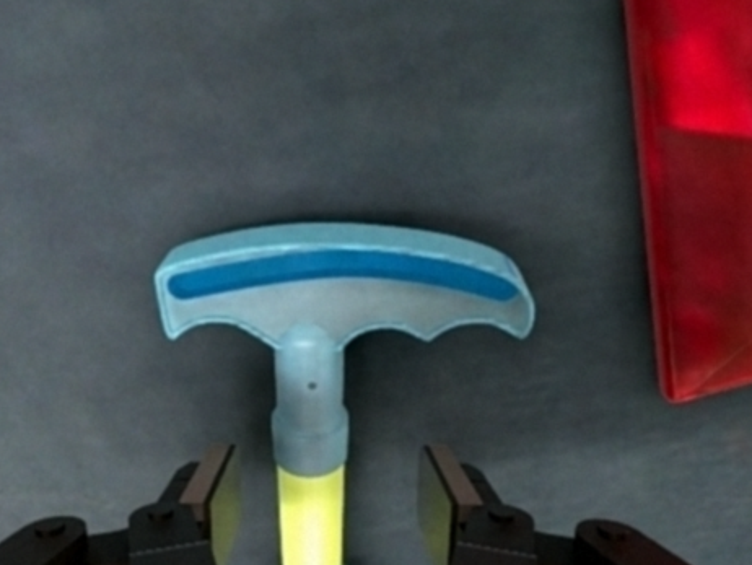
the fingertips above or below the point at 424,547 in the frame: above
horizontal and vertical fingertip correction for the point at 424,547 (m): right 0.031, then down 0.038
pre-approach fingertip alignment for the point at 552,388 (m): right 0.060, then up 0.023
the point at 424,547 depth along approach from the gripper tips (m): 0.033
